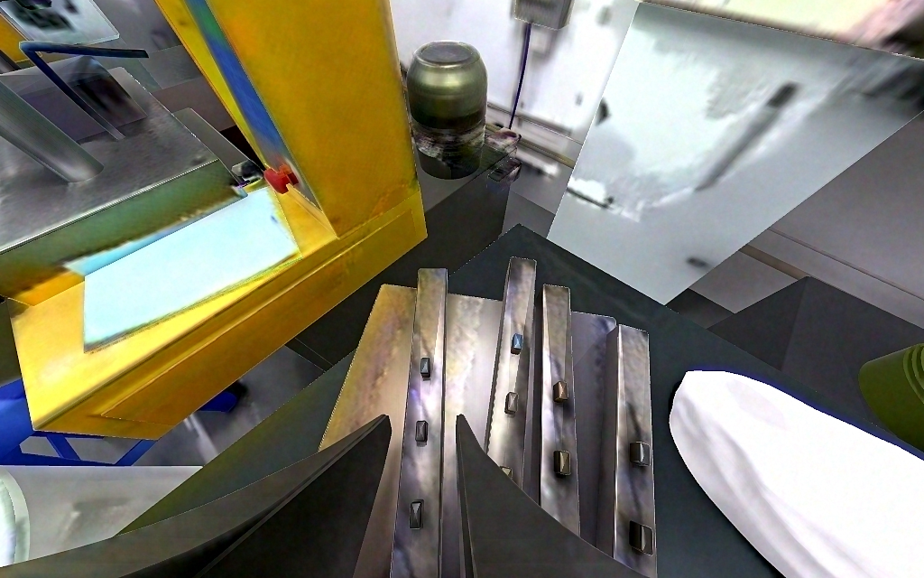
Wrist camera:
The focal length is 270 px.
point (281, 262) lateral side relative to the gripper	left
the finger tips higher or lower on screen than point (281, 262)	lower
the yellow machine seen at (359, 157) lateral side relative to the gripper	left
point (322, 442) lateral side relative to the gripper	left
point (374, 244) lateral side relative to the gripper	left
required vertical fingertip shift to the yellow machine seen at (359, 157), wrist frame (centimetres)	7.0 up
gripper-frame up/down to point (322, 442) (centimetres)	3.1 down
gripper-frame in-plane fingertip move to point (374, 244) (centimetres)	13.5 left and 7.0 down
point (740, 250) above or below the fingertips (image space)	above
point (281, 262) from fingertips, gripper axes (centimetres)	23.2 left, 5.6 down and 27.0 forward
